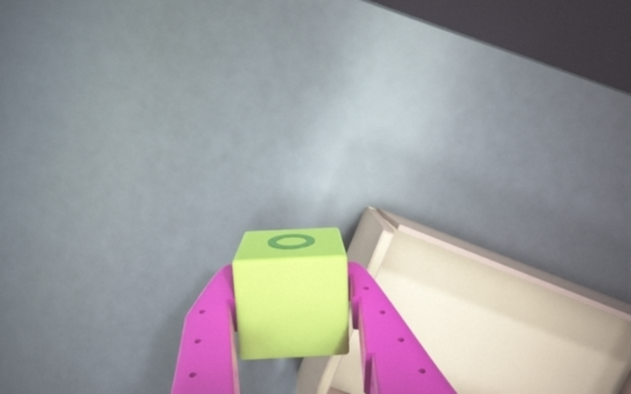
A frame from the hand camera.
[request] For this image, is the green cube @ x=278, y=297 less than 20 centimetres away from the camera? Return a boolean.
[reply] true
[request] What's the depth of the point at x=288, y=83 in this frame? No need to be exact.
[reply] 22 centimetres
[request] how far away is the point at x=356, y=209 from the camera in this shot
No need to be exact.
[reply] 23 centimetres
